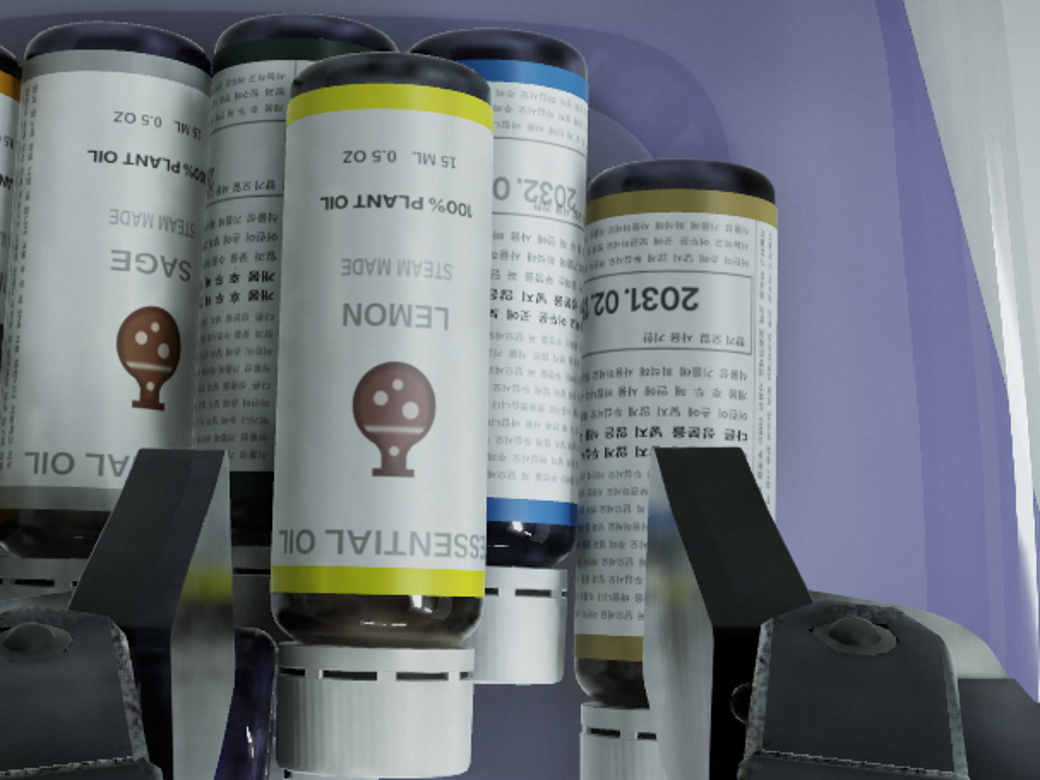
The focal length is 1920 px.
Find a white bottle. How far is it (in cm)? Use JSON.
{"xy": [425, 194], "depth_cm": 20.9}
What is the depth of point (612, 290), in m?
0.23
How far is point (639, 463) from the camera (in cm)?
22.4
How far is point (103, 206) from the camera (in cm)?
22.8
